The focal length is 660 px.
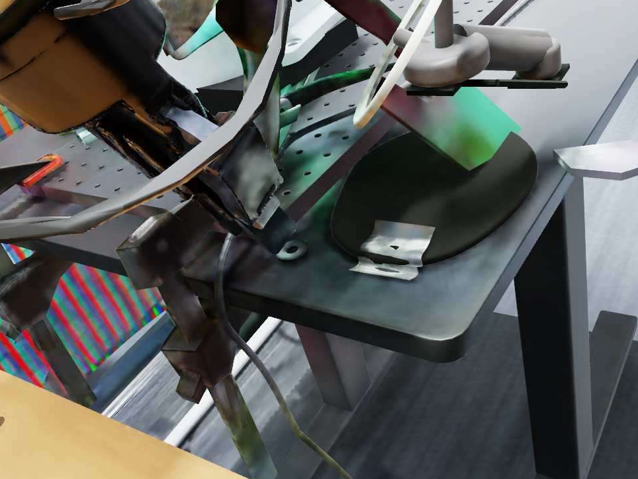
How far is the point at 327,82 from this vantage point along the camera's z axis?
0.45 m

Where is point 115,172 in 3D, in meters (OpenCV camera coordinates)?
(-0.168, -0.055, 0.544)

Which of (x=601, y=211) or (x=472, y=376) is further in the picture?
(x=601, y=211)

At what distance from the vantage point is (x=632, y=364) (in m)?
1.31

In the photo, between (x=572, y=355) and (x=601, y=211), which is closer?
(x=572, y=355)

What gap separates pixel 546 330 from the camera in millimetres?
861

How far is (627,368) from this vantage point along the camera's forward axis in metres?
1.30

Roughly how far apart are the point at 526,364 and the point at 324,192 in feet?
1.92

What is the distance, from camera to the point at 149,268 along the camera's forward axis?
0.38 metres

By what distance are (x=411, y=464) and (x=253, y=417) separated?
377 mm

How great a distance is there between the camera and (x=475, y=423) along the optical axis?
1.29m

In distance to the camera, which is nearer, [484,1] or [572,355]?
[484,1]

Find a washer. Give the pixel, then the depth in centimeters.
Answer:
(288, 246), 40.8 centimeters

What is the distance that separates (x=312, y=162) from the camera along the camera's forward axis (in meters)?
0.47

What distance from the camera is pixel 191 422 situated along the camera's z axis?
144.9cm

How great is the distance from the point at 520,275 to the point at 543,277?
0.096 feet

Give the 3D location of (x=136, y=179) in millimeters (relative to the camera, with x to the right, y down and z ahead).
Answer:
(-145, -48, 523)

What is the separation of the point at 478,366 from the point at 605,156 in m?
1.08
